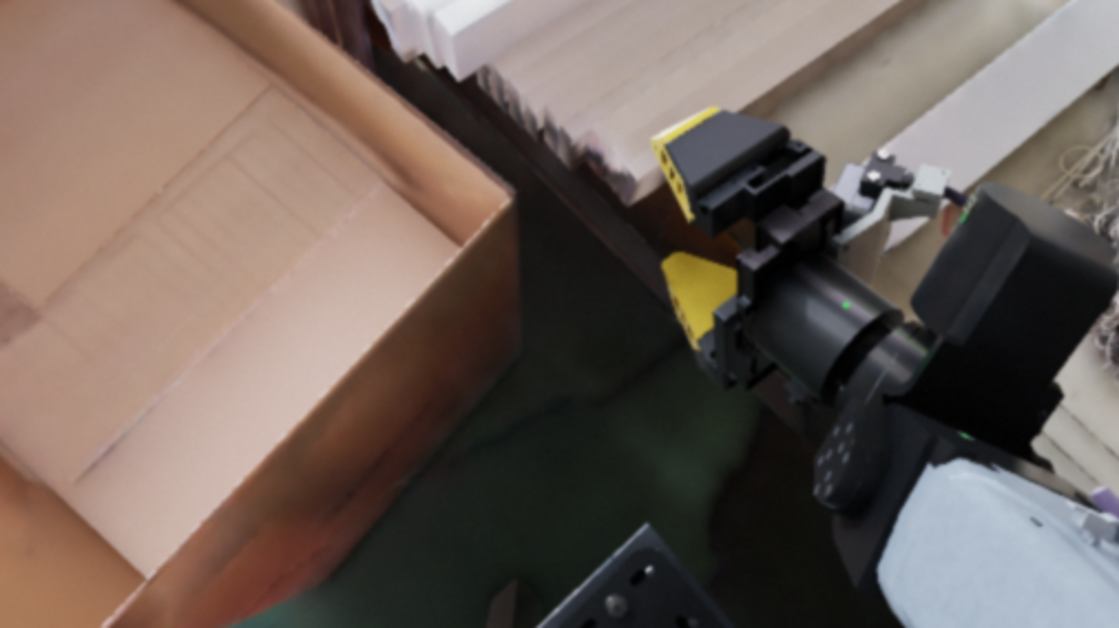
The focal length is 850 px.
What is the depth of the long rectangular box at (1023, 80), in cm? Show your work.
Physical size ~ 5.2 cm
Edges: (1002, 53), (1052, 117)
Size in the image = sqrt((1052 - 1002)**2 + (117 - 53)**2) = 81 px
Depth = focal length * physical size / size in the image = 850 * 5.2 / 81 = 54.6 cm
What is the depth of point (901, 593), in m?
0.260
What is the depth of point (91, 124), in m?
0.838
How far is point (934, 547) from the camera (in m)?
0.252
